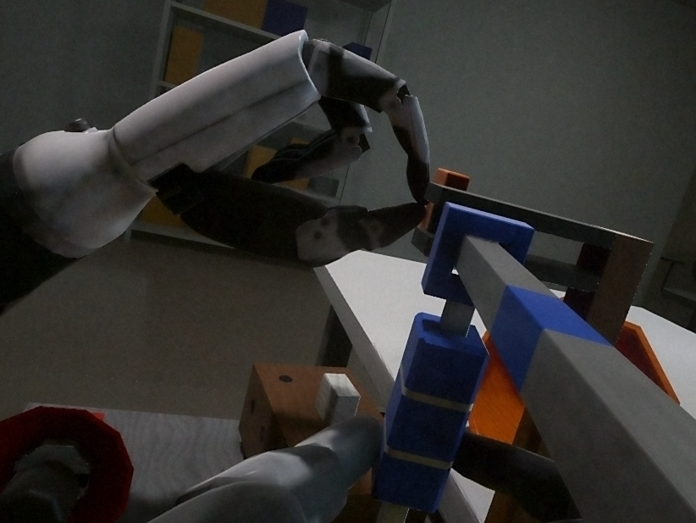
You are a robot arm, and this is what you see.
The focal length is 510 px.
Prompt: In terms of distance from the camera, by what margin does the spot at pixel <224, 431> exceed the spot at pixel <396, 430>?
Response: 10.1 in

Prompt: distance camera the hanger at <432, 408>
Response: 4.7 in

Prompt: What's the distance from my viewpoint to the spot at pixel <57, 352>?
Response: 68.4 in

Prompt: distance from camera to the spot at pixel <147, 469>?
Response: 12.7 in

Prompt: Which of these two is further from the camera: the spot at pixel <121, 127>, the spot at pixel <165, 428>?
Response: the spot at pixel <165, 428>

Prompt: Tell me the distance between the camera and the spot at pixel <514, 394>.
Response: 13.5 in

